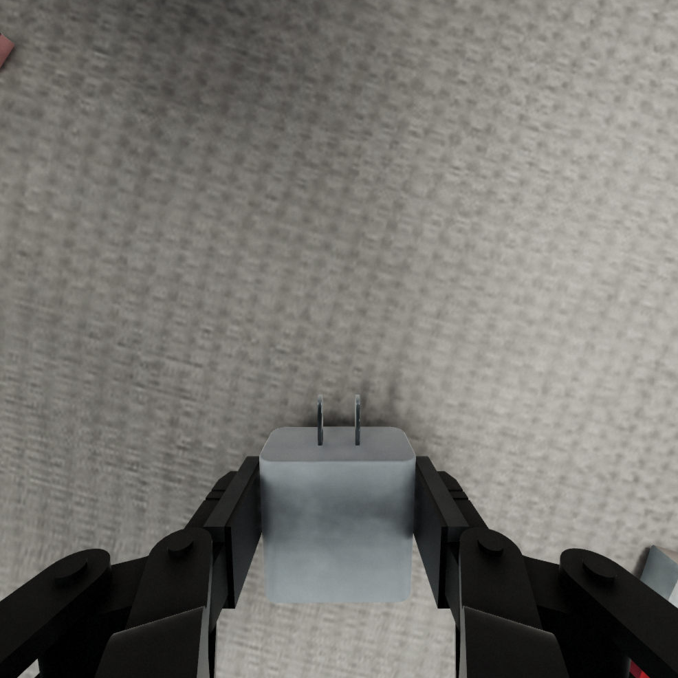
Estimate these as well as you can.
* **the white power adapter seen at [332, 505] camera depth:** 89 millimeters
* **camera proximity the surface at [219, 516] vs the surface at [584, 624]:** The surface at [584, 624]
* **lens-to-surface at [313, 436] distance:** 106 millimeters
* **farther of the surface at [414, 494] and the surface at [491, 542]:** The surface at [414, 494]
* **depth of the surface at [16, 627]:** 45 millimeters
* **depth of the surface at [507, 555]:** 58 millimeters
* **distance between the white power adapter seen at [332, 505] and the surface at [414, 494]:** 26 millimeters
